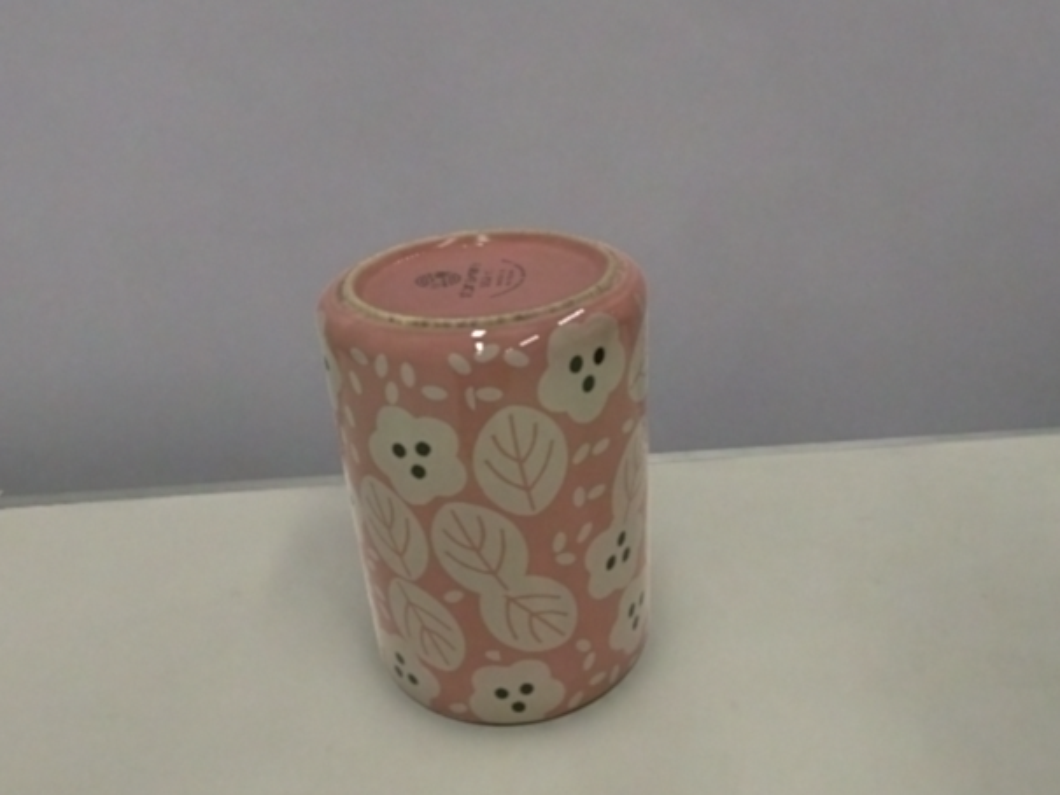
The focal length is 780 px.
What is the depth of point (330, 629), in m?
0.257
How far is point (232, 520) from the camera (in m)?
0.318
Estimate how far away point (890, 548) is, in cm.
27.4
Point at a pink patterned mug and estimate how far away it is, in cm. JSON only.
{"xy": [494, 573], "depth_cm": 19.2}
